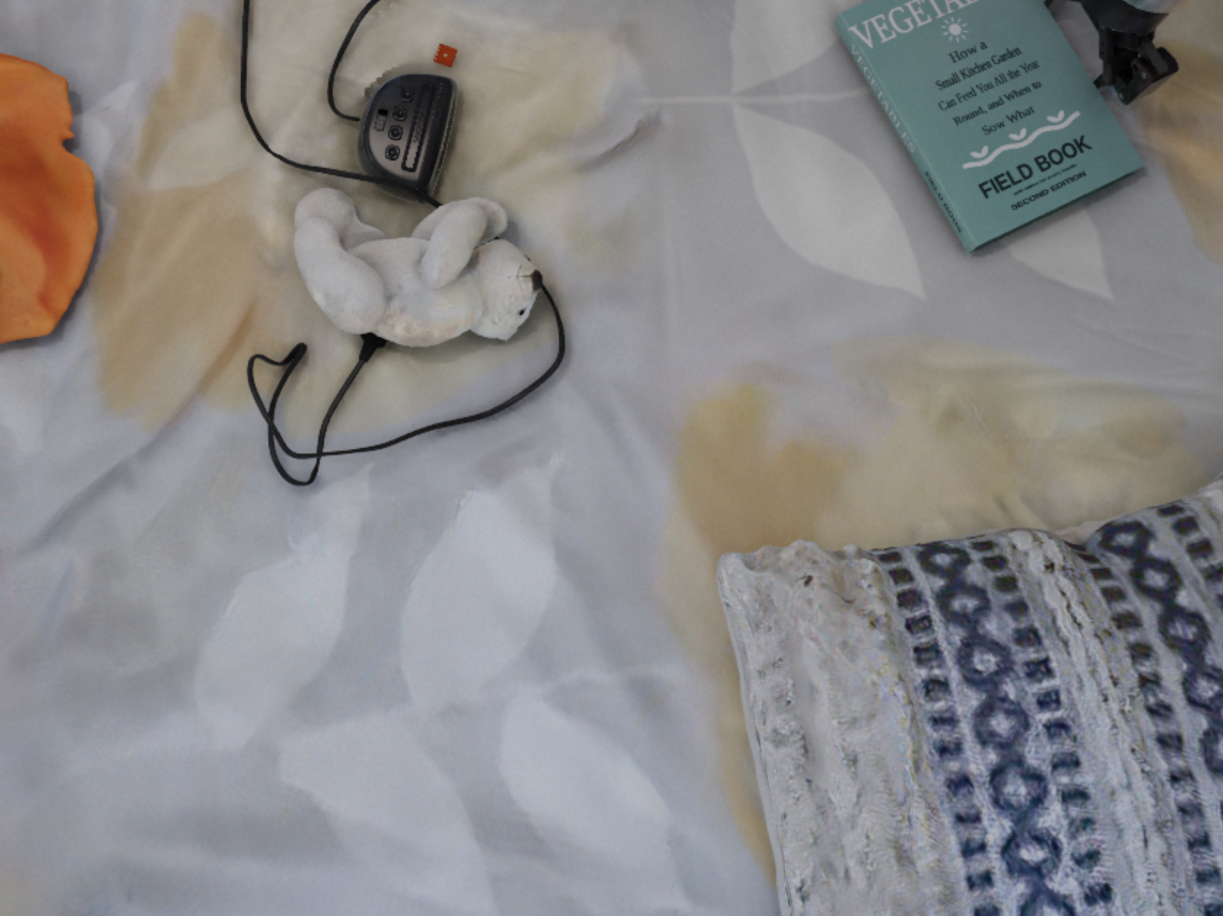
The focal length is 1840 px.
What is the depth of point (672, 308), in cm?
142.3
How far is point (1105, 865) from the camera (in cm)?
120.2
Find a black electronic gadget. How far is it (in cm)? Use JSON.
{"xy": [390, 148], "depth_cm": 141.6}
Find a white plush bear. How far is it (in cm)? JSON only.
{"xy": [340, 273], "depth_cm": 133.9}
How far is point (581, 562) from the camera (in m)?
1.36
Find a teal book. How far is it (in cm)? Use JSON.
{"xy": [1003, 56], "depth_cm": 146.9}
